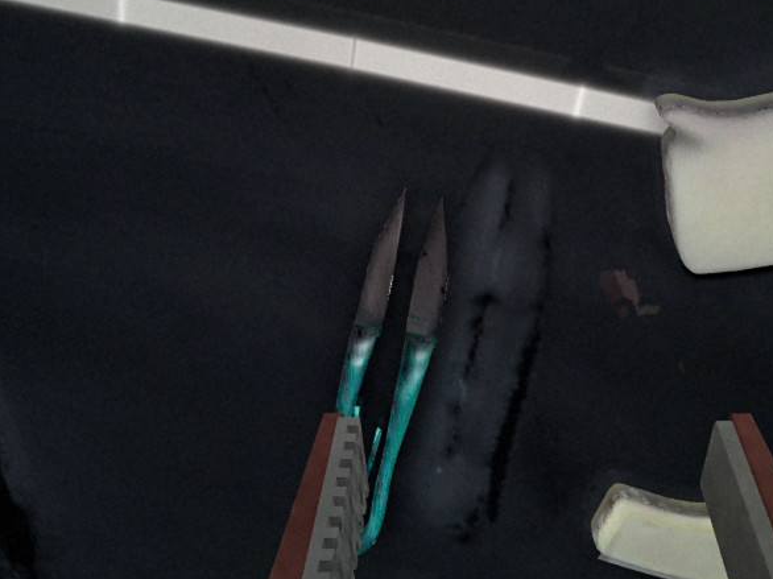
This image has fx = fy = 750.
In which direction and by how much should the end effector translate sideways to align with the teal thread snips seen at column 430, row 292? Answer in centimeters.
left by 2.3 cm
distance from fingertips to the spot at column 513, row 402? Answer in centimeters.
about 5.9 cm
